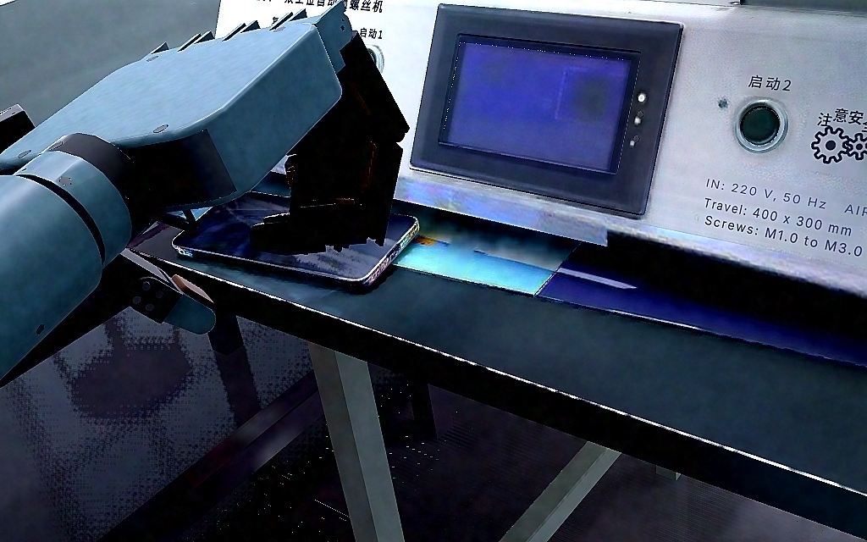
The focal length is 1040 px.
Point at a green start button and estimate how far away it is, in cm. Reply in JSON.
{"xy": [754, 123], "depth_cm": 47.6}
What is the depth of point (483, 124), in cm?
56.5
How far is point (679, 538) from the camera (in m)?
1.338
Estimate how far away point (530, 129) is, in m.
0.547
